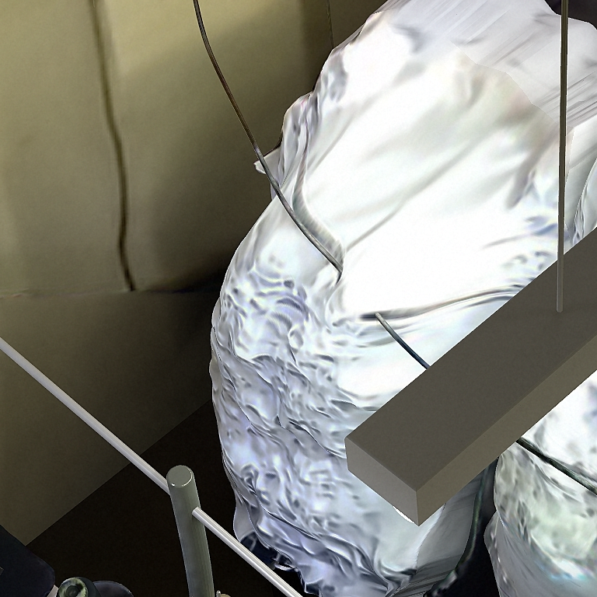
Question: Quick one: depth of pixel (396, 281)?
A: 5.2 ft
B: 3.5 ft
C: 7.5 ft
Answer: C: 7.5 ft

Question: Pixel (375, 72) and pixel (396, 281): distance?
A: 1.1 ft
B: 0.5 ft
C: 0.7 ft
Answer: A: 1.1 ft

Question: Looking at this photo, what's the depth of pixel (449, 406)?
A: 3.2 ft
B: 6.0 ft
C: 11.2 ft
Answer: A: 3.2 ft

